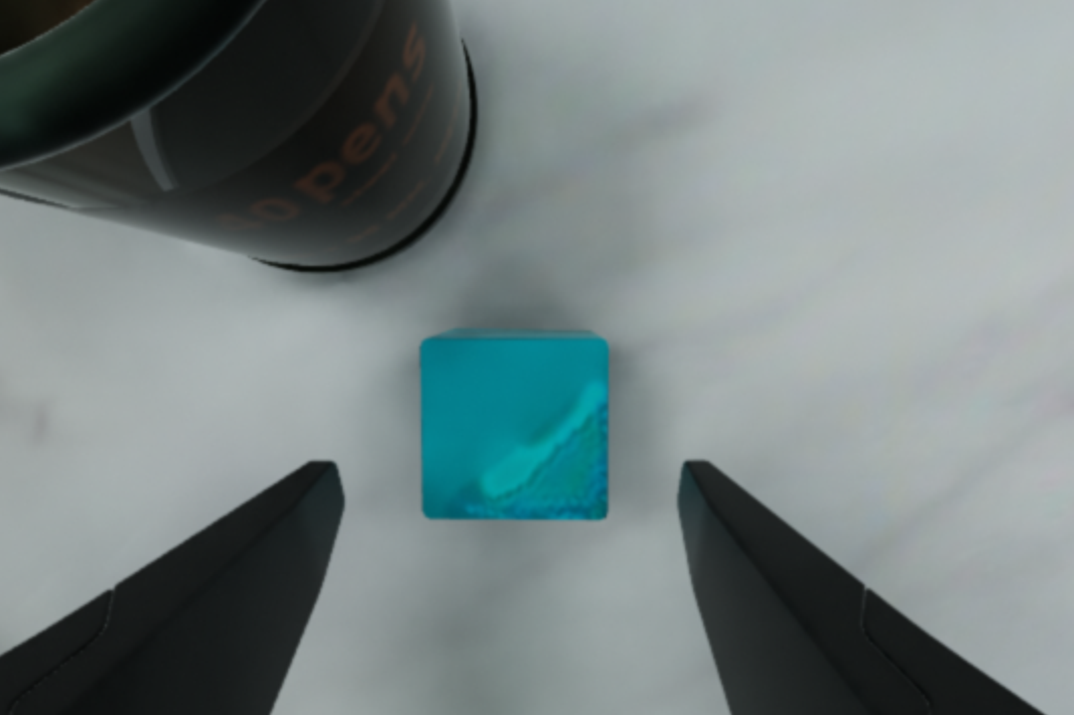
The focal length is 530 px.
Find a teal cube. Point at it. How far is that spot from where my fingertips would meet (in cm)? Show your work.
Where the fingertips would meet: at (510, 486), depth ≈ 9.5 cm
Teal cube: at (486, 427), depth ≈ 10.7 cm
Forward = object depth − fingertip depth = 10.7 − 9.5 = 1.2 cm
Right of the fingertips ≈ -0.6 cm
Down from the fingertips ≈ -0.9 cm
Straight-line distance = √(forward² + right² + down²) = √(1.2² + (-0.6)² + (-0.9)²) = 1.6 cm
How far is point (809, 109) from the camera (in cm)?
14.1
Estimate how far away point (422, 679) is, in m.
0.152
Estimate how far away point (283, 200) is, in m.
0.083
